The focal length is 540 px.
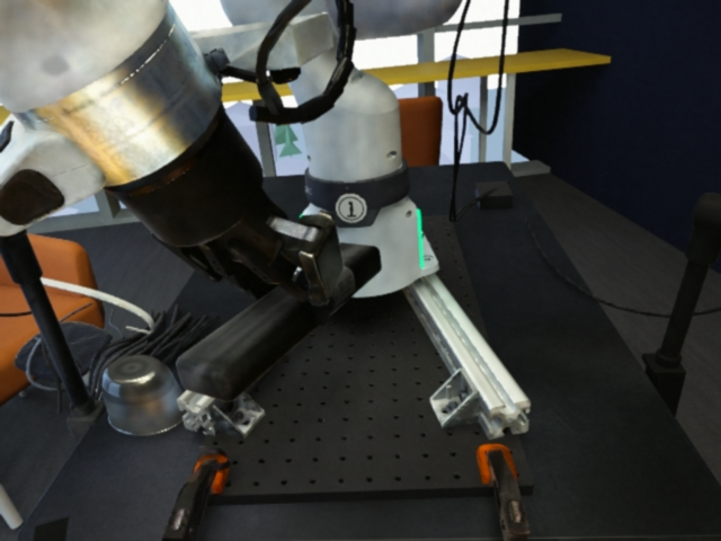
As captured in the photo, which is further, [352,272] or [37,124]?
[352,272]

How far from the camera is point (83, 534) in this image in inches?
18.24

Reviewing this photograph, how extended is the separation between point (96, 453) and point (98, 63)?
0.459m

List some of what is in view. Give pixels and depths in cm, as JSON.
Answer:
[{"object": "metal container", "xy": [144, 378], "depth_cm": 55.4}, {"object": "power brick", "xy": [211, 358], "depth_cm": 33.1}]

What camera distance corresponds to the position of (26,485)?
58.16 inches

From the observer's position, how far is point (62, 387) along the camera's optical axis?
1852 mm

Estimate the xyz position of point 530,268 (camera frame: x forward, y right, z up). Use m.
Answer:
(0.812, 0.256, 0.003)

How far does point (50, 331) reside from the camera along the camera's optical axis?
541mm

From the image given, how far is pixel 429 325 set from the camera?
654 mm

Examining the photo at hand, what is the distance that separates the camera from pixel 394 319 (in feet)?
2.289

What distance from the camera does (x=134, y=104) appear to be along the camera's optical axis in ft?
0.746

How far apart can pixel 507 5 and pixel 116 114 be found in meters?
0.338

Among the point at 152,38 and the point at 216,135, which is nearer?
the point at 152,38

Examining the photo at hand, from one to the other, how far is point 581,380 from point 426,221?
458mm

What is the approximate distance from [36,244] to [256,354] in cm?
139.6

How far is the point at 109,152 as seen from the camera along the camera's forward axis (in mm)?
238

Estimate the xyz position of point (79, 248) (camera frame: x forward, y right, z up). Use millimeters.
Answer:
(1441, -752, 59)
